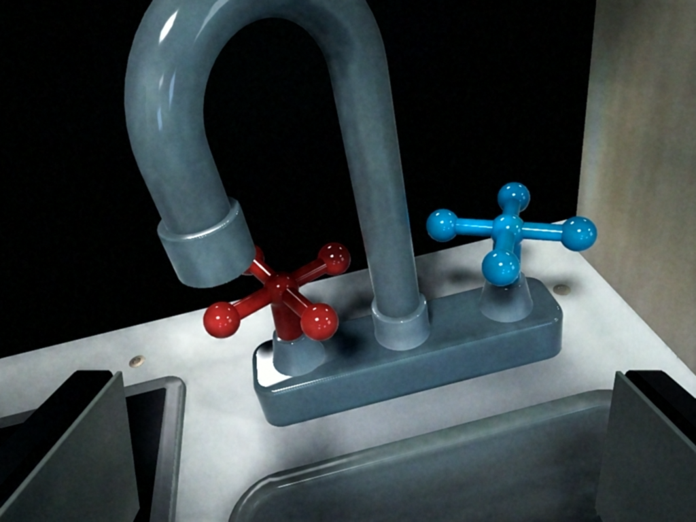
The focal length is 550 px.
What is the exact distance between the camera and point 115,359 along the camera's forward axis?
0.27 m

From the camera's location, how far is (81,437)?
83mm

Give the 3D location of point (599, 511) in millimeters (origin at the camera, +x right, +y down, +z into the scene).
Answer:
(48, 48, 104)

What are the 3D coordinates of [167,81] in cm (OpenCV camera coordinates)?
(-3.9, -3.9, 11.8)

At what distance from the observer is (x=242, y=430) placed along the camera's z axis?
22.5cm

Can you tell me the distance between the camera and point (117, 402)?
96 millimetres

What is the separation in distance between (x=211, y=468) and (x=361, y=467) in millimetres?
60

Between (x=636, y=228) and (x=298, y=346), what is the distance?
0.476 ft

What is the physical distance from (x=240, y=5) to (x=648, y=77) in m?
0.15

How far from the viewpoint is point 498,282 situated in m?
0.18

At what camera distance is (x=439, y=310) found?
231 mm

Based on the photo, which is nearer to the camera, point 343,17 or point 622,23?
point 343,17

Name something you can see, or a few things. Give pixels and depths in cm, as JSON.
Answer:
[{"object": "red faucet handle", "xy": [315, 322], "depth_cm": 17.9}, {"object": "blue faucet handle", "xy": [499, 272], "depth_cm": 18.2}, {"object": "faucet spout", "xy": [168, 134], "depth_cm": 12.2}]

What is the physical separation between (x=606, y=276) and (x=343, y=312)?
0.413ft

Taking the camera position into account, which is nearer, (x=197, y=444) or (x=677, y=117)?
(x=677, y=117)

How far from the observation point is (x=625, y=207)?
227mm

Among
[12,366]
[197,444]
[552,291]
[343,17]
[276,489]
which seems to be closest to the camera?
[343,17]

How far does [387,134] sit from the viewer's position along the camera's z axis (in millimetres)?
168
